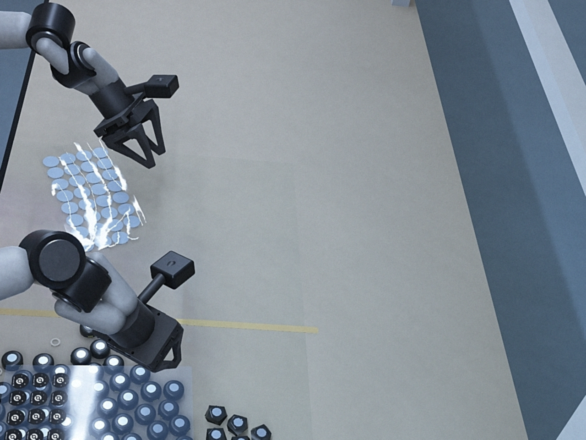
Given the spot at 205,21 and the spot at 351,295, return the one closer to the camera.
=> That would be the spot at 351,295.
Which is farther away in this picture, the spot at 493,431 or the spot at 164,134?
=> The spot at 164,134 sits farther back.
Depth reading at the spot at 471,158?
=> Around 297 centimetres.
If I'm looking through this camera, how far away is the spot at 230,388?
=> Somewhere near 132 centimetres.
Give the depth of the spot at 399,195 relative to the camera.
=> I'd estimate 167 centimetres.
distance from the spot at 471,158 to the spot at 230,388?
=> That's roughly 183 centimetres.
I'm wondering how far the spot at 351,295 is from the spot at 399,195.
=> They're about 27 centimetres apart.
